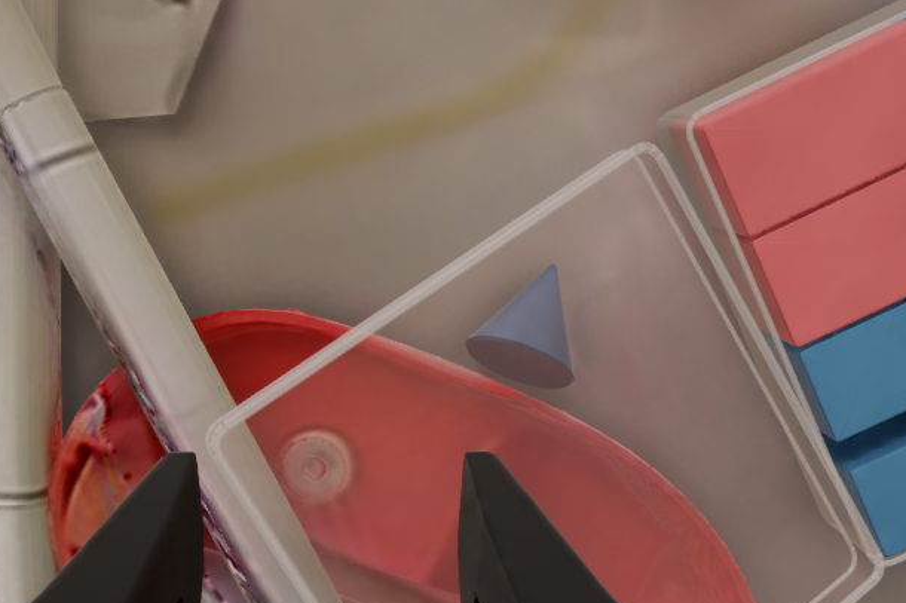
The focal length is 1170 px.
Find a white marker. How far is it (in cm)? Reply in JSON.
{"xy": [103, 278], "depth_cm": 18.3}
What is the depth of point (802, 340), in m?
0.192
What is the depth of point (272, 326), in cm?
20.1
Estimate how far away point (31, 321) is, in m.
0.198
